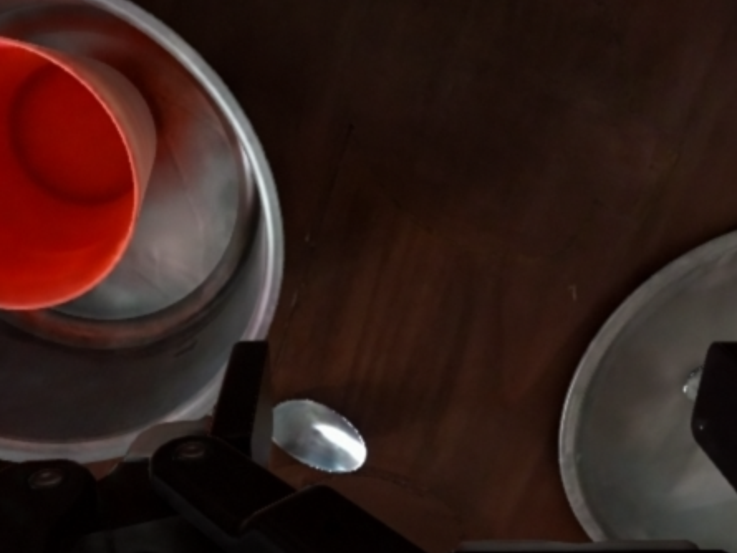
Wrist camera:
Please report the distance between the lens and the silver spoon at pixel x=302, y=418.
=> About 356 millimeters from the camera.
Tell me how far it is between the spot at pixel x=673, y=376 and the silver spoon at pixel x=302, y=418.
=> ~163 millimeters
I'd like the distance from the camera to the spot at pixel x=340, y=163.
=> Approximately 323 millimeters.
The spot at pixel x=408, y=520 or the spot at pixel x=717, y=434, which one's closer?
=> The spot at pixel x=717, y=434 sits closer.
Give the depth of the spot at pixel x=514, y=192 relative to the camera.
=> Approximately 330 millimeters.
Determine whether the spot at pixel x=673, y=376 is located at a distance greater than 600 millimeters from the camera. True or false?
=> false
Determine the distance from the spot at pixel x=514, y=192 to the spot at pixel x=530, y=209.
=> About 10 millimeters, straight-line.
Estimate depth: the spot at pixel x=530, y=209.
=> 333 millimeters, roughly.
